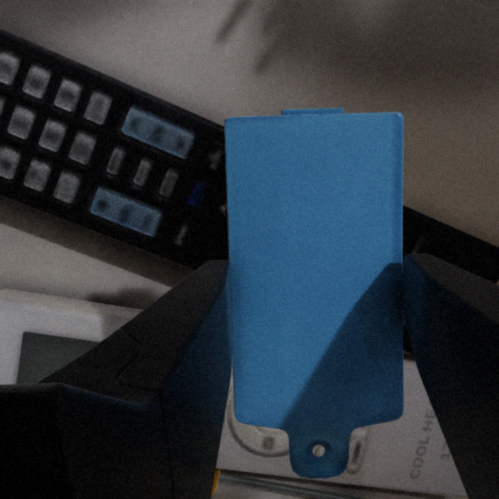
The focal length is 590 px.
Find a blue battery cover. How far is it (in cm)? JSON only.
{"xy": [314, 182], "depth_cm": 11.1}
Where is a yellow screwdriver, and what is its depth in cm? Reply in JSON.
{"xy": [291, 488], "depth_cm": 23.0}
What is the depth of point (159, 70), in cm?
20.6
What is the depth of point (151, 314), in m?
0.08
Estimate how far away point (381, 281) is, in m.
0.11
